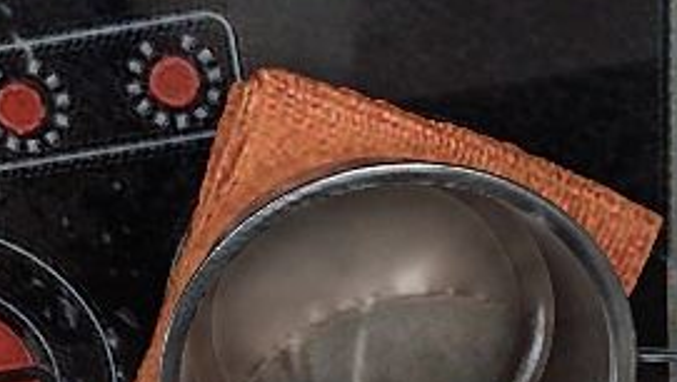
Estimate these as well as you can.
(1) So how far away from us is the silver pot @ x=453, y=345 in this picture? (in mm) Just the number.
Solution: 176
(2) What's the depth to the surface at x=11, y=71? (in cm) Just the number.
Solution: 13.8
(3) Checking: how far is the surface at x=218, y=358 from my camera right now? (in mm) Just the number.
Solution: 165
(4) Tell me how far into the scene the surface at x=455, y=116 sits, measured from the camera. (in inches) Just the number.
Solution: 6.4
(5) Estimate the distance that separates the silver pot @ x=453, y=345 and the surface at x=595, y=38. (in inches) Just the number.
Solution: 3.2
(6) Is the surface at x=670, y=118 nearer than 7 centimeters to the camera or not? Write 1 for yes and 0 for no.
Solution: 0
